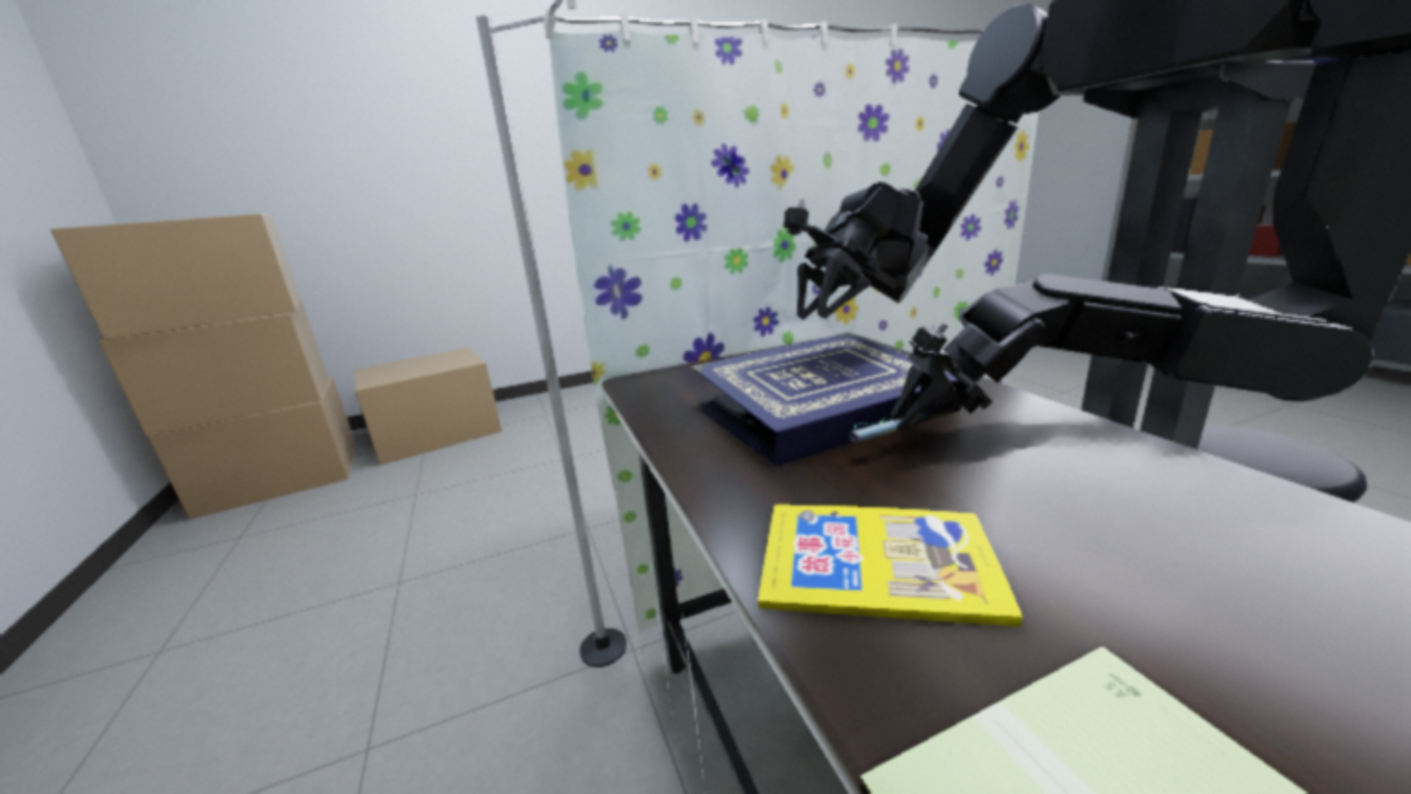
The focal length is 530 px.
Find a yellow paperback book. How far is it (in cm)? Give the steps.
Position in the image: (884, 557)
Opposite edges: (766, 554), (1002, 570)
Size in pixels = sqrt((1002 - 766)^2 + (570 - 554)^2) = 237 px
Physical size ≈ 20.5 cm
Depth = focal length * physical size / size in pixels = 530 * 20.5 / 237 = 45.8 cm
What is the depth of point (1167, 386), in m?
0.798
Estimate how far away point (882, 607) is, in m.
0.437
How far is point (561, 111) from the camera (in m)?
0.914
